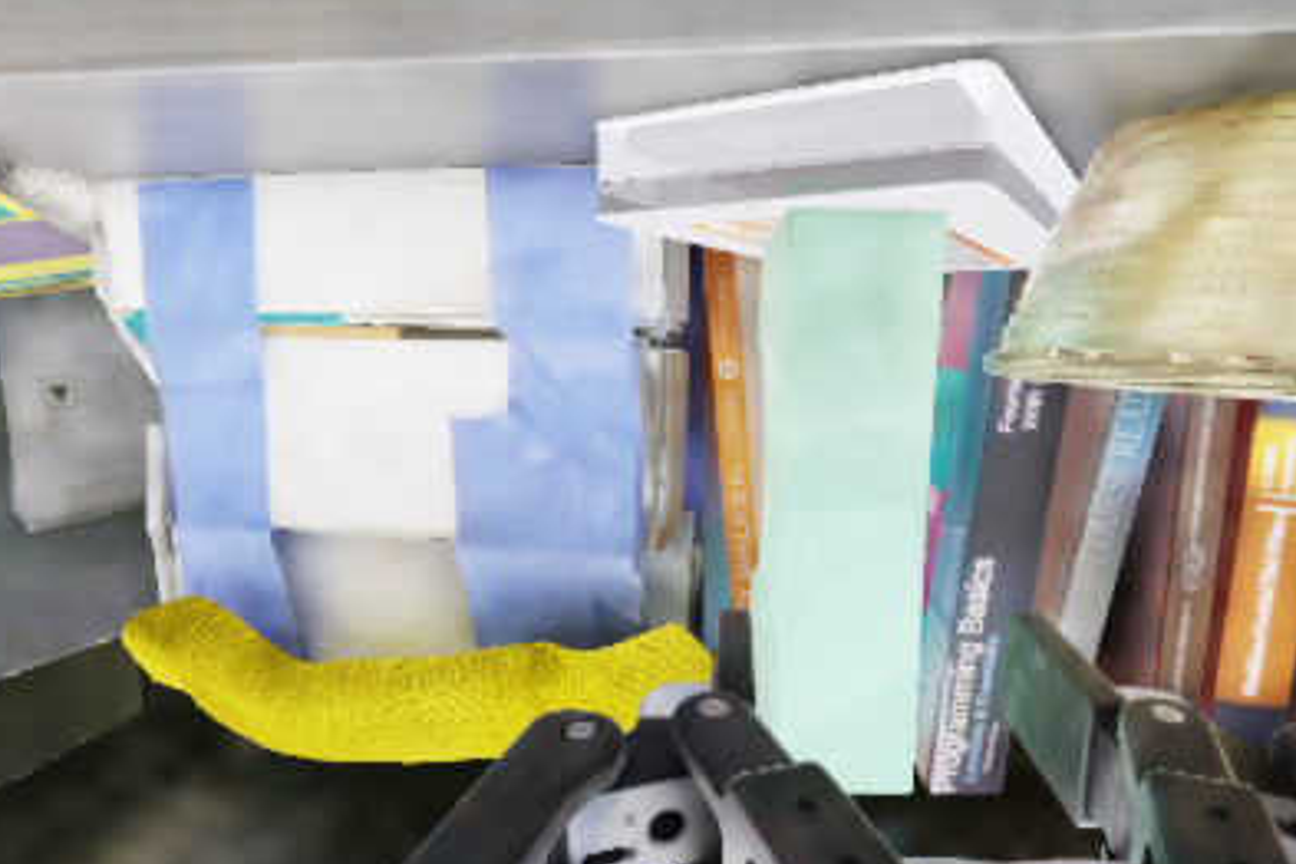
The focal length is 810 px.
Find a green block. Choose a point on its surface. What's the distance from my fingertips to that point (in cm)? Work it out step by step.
Where the fingertips would meet: pixel (876, 650), depth: about 16.5 cm
Green block: pixel (859, 565), depth: about 19.8 cm
Ahead = object depth - fingertip depth = 19.8 - 16.5 = 3.3 cm
Right of the fingertips: about 0.3 cm
Down from the fingertips: about -1.2 cm
Straight-line distance = sqrt(ahead^2 + right^2 + down^2) = sqrt(3.3^2 + 0.3^2 + (-1.2)^2) = 3.5 cm
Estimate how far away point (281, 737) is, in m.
0.257
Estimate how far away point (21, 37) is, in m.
0.174
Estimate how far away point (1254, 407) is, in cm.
33.0
